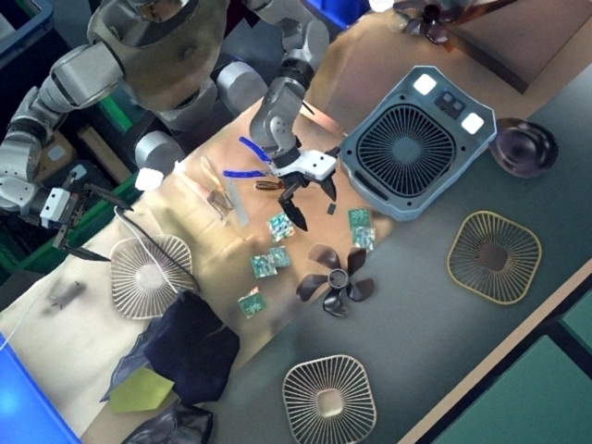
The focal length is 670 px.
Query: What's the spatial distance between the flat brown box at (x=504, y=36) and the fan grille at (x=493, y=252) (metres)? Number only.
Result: 0.43
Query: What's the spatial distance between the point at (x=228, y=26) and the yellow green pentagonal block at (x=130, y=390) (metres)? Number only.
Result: 1.30
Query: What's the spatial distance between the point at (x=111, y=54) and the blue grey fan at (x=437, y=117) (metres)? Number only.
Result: 0.61
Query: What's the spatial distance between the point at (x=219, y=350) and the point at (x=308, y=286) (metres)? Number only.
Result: 0.20
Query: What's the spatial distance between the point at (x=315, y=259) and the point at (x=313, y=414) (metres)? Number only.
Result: 0.28
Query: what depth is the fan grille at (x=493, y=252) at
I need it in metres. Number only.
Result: 1.23
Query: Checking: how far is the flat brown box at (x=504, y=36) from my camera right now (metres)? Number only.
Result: 1.30
